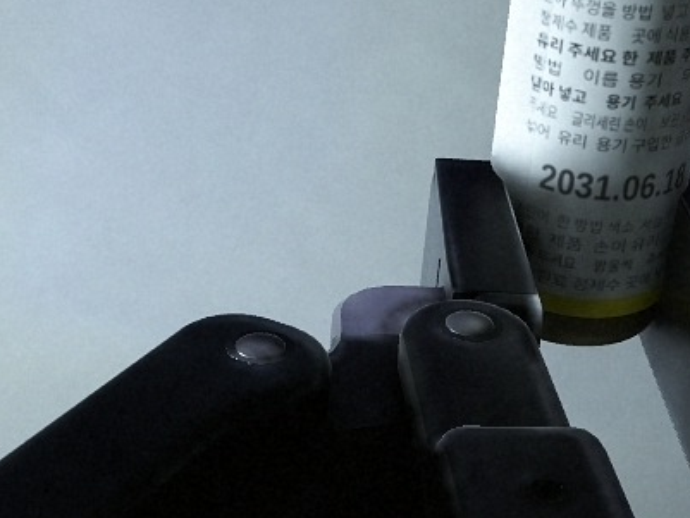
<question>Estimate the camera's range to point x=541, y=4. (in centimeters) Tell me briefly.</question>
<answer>Depth: 14.9 cm.</answer>
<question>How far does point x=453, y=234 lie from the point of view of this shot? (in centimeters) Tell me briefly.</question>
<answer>That's 14.8 cm.</answer>
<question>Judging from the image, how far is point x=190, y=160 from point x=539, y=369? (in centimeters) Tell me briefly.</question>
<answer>Around 17.3 cm.</answer>
